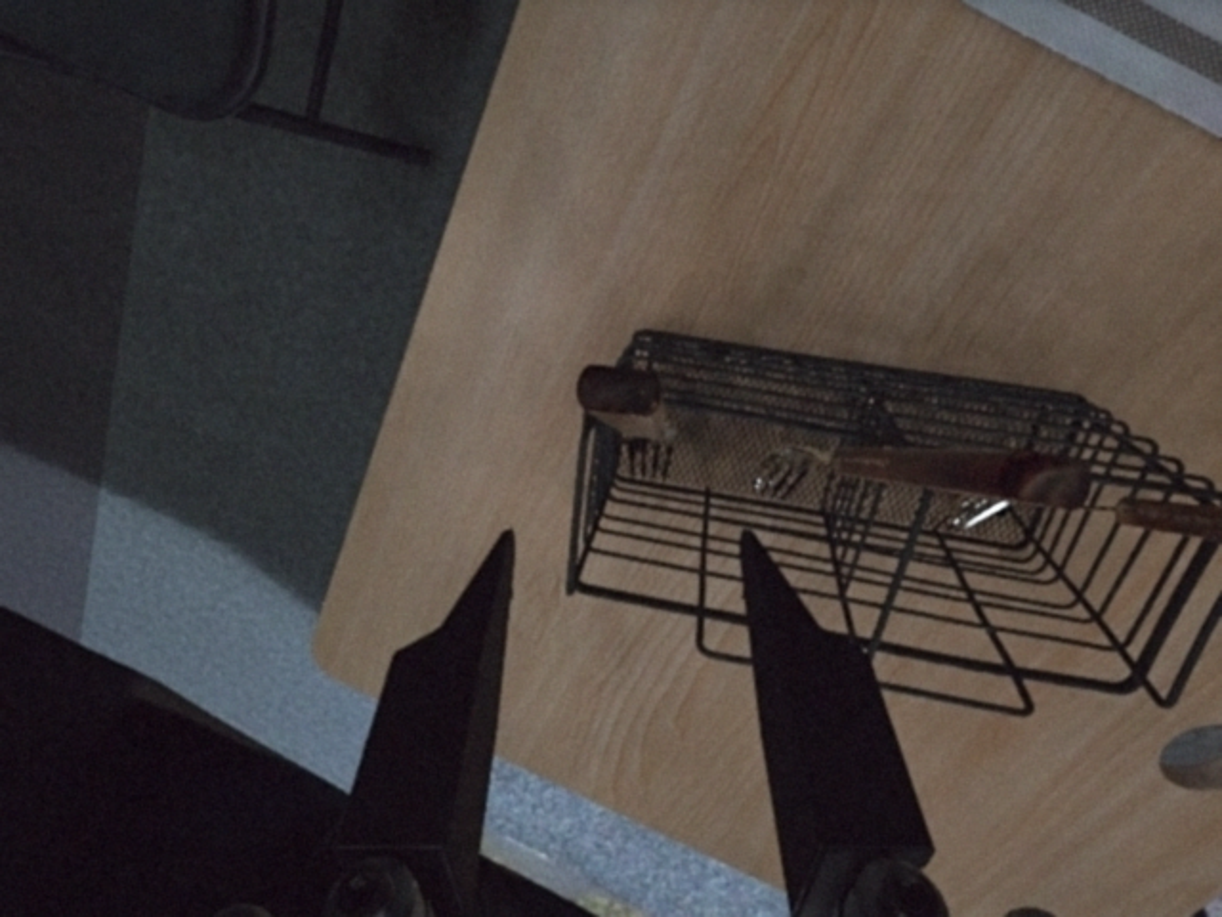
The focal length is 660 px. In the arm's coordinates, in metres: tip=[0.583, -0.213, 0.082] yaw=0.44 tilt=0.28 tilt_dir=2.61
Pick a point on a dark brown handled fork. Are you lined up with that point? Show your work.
Dark brown handled fork: at (644, 409)
Going straight down, the gripper lands at: (654, 429)
Gap right in the picture ≈ 0.001 m
Gap up in the picture ≈ 0.019 m
Picture right, in the arm's axes = (cos(yaw), sin(yaw)) = (cos(0.44), sin(0.44)) = (0.905, 0.426)
Picture up, in the arm's axes = (-sin(yaw), cos(yaw)) = (-0.426, 0.905)
Move = gap right · picture right + gap up · picture up = 0.001 · (0.905, 0.426) + 0.019 · (-0.426, 0.905) = (-0.007, 0.018) m
Goal = tip + move = (0.583, -0.213) + (-0.007, 0.018) = (0.576, -0.195) m
Distance to move = √((-0.007)² + 0.018²) = 0.019 m
Lined up (within 0.02 m)? 0.019 < 0.02, so yes
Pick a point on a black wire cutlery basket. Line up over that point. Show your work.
Black wire cutlery basket: at (1154, 640)
Going straight down, the gripper lands at: (654, 429)
Gap right in the picture ≈ 0.168 m
Gap up in the picture ≈ -0.081 m
Picture right, in the arm's axes = (cos(yaw), sin(yaw)) = (cos(0.44), sin(0.44)) = (0.905, 0.426)
Picture up, in the arm's axes = (-sin(yaw), cos(yaw)) = (-0.426, 0.905)
Move = gap right · picture right + gap up · picture up = 0.168 · (0.905, 0.426) + (-0.081) · (-0.426, 0.905) = (0.187, -0.002) m
Goal = tip + move = (0.583, -0.213) + (0.187, -0.002) = (0.770, -0.215) m
Distance to move = √(0.187² + (-0.002)²) = 0.187 m
Lined up before the move (within 0.02 m)? 0.187 ≥ 0.02, so no
